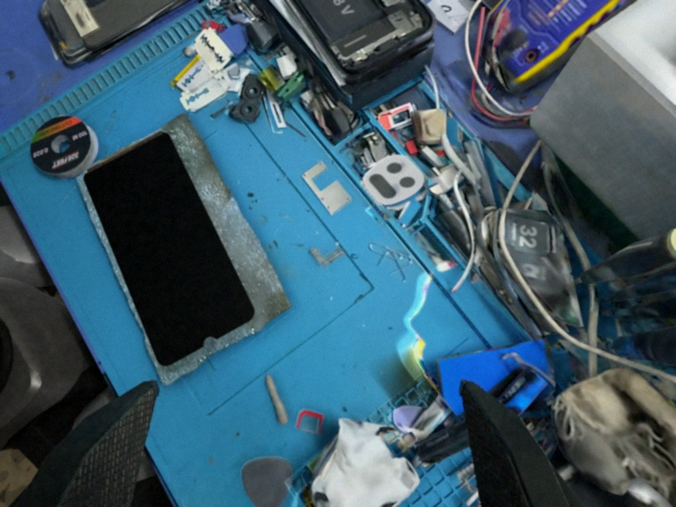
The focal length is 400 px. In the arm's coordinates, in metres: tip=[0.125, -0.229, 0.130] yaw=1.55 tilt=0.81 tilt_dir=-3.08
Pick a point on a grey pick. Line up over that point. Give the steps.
Grey pick: at (269, 475)
Going straight down, the gripper lands at: (343, 362)
Offset right in the picture ≈ -0.048 m
Offset up in the picture ≈ -0.070 m
Picture right, in the arm's axes = (cos(yaw), sin(yaw)) = (cos(1.55), sin(1.55)) = (0.021, 1.000)
Picture up, in the arm's axes = (-sin(yaw), cos(yaw)) = (-1.000, 0.021)
Move = offset right × picture right + offset up × picture up = -0.048 × (0.021, 1.000) + (-0.070) × (-1.000, 0.021) = (0.069, -0.049) m
Target = tip + move = (0.125, -0.229) + (0.069, -0.049) = (0.194, -0.278) m
Length of the move = √(0.069² + (-0.049)²) = 0.085 m
Lined up already (within 0.02 m)? 0.085 ≥ 0.02, so no
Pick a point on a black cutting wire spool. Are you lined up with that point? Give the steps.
Black cutting wire spool: at (40, 150)
Going straight down, the gripper lands at: (343, 362)
Offset right in the picture ≈ -0.236 m
Offset up in the picture ≈ 0.158 m
Picture right, in the arm's axes = (cos(yaw), sin(yaw)) = (cos(1.55), sin(1.55)) = (0.021, 1.000)
Picture up, in the arm's axes = (-sin(yaw), cos(yaw)) = (-1.000, 0.021)
Move = offset right × picture right + offset up × picture up = -0.236 × (0.021, 1.000) + 0.158 × (-1.000, 0.021) = (-0.163, -0.233) m
Target = tip + move = (0.125, -0.229) + (-0.163, -0.233) = (-0.038, -0.462) m
Length of the move = √((-0.163)² + (-0.233)²) = 0.284 m
Lined up (within 0.02 m)? 0.284 ≥ 0.02, so no
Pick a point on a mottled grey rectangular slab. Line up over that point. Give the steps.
Mottled grey rectangular slab: at (261, 288)
Going straight down, the gripper lands at: (343, 362)
Offset right in the picture ≈ -0.056 m
Offset up in the picture ≈ 0.048 m
Picture right, in the arm's axes = (cos(yaw), sin(yaw)) = (cos(1.55), sin(1.55)) = (0.021, 1.000)
Picture up, in the arm's axes = (-sin(yaw), cos(yaw)) = (-1.000, 0.021)
Move = offset right × picture right + offset up × picture up = -0.056 × (0.021, 1.000) + 0.048 × (-1.000, 0.021) = (-0.049, -0.055) m
Target = tip + move = (0.125, -0.229) + (-0.049, -0.055) = (0.076, -0.284) m
Length of the move = √((-0.049)² + (-0.055)²) = 0.074 m
Lined up already (within 0.02 m)? 0.074 ≥ 0.02, so no
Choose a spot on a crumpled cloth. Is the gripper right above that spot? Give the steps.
Crumpled cloth: at (630, 432)
Going straight down, the gripper lands at: (343, 362)
Offset right in the picture ≈ 0.152 m
Offset up in the picture ≈ -0.032 m
Picture right, in the arm's axes = (cos(yaw), sin(yaw)) = (cos(1.55), sin(1.55)) = (0.021, 1.000)
Picture up, in the arm's axes = (-sin(yaw), cos(yaw)) = (-1.000, 0.021)
Move = offset right × picture right + offset up × picture up = 0.152 × (0.021, 1.000) + (-0.032) × (-1.000, 0.021) = (0.035, 0.151) m
Target = tip + move = (0.125, -0.229) + (0.035, 0.151) = (0.160, -0.078) m
Length of the move = √(0.035² + 0.151²) = 0.155 m
Lined up (within 0.02 m)? 0.155 ≥ 0.02, so no
